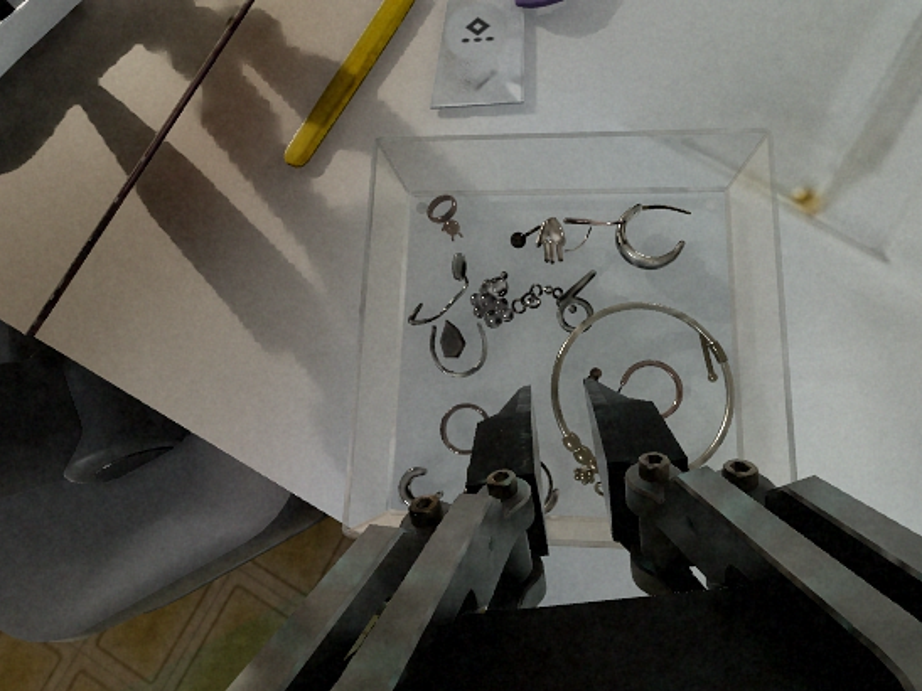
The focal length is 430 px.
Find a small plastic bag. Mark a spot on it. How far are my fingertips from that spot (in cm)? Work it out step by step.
Where the fingertips would meet: pixel (557, 391), depth ≈ 14.3 cm
Small plastic bag: pixel (477, 26), depth ≈ 17.8 cm
Forward = object depth − fingertip depth = 17.8 − 14.3 = 3.5 cm
Right of the fingertips ≈ -3.0 cm
Down from the fingertips ≈ -14.8 cm
Total distance = √(forward² + right² + down²) = √(3.5² + (-3.0)² + (-14.8)²) = 15.5 cm
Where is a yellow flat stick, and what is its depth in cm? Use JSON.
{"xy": [376, 36], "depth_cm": 17.9}
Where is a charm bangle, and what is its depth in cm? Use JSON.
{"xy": [585, 459], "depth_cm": 14.1}
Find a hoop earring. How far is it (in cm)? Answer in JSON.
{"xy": [619, 235], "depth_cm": 15.2}
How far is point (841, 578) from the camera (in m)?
0.043
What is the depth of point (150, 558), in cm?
64.5
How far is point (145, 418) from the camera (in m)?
0.620
